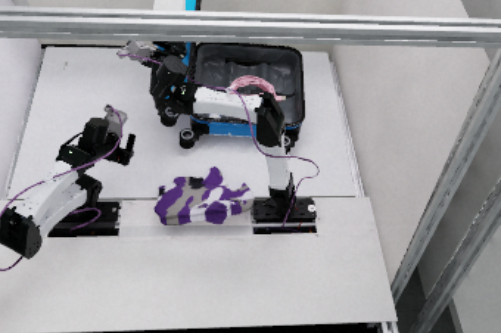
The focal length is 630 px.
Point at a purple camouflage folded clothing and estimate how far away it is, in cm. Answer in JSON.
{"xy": [189, 207], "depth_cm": 189.7}
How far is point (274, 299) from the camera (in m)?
1.79
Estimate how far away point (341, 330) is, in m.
1.82
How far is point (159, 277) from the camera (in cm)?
180.8
